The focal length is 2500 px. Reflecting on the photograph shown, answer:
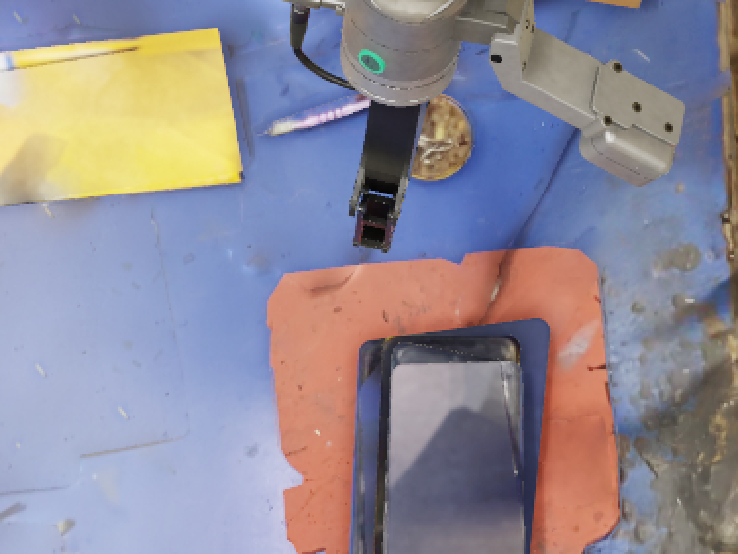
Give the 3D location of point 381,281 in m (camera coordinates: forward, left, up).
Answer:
(1.484, -0.008, -0.003)

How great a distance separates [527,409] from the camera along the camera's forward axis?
1.453 meters

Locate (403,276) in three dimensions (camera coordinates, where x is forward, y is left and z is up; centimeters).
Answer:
(148.5, -2.0, 0.1)

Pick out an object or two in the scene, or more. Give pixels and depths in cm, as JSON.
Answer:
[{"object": "dark grey phone", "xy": [446, 415], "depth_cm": 142.6}, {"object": "pink screwdriver", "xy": [324, 110], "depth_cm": 149.9}, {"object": "yellow packet", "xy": [146, 97], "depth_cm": 150.8}]

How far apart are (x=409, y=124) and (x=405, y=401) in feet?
0.823

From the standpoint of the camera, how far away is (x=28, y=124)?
150.5 cm

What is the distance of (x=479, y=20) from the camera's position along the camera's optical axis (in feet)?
3.761

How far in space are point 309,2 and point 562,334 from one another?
36.7cm

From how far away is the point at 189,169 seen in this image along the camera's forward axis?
4.916 ft

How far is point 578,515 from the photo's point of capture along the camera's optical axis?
1.453m

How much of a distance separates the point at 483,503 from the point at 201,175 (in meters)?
0.264

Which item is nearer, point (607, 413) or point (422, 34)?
point (422, 34)

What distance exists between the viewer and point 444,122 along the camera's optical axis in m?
1.500

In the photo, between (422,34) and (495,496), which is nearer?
(422,34)

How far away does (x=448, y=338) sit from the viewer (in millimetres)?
1454

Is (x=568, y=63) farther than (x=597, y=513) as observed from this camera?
No

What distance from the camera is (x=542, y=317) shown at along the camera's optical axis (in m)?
1.479

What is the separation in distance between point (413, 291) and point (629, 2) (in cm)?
22.0
